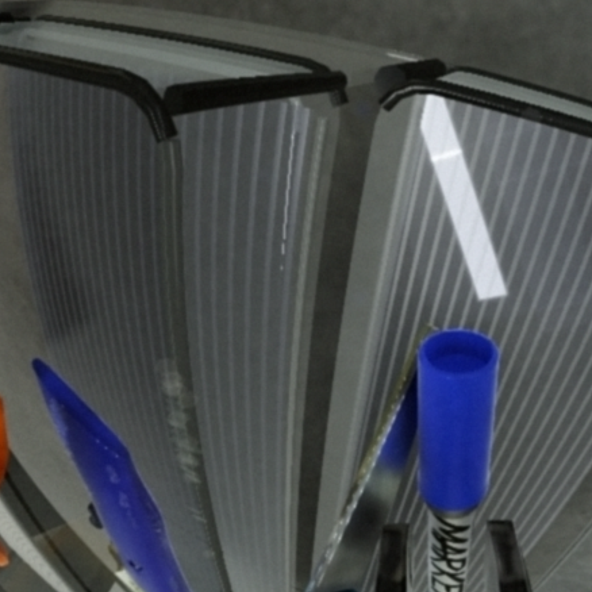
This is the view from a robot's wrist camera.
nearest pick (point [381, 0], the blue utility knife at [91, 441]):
point [381, 0]
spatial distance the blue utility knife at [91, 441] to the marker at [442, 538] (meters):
0.092
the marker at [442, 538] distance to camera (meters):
0.115
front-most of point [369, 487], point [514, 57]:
point [514, 57]
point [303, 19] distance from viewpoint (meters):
0.092
